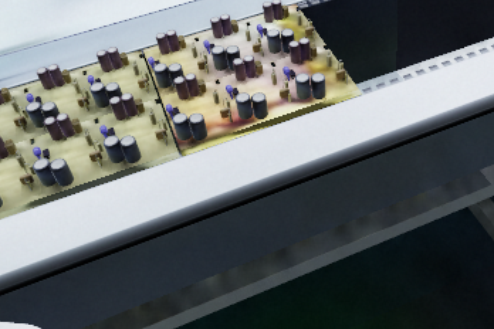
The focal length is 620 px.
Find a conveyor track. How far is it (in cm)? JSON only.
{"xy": [19, 261], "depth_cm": 40.8}
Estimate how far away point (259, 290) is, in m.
0.543
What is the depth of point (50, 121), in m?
0.479
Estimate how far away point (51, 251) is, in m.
0.412
